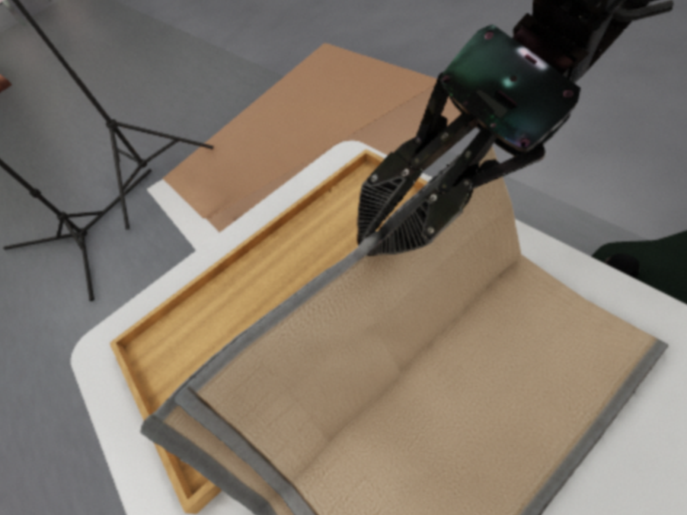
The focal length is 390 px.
[request] What is the depth value of the surface at column 590, row 431?
[reply] 38.7 centimeters
[request] The surface at column 580, row 464 or the wooden tray at column 155, row 314: which one is nearer the camera?
[reply] the surface at column 580, row 464
[request] Depth comparison between the surface at column 417, row 186 and the surface at column 21, row 453: which is farther?
[reply] the surface at column 21, row 453
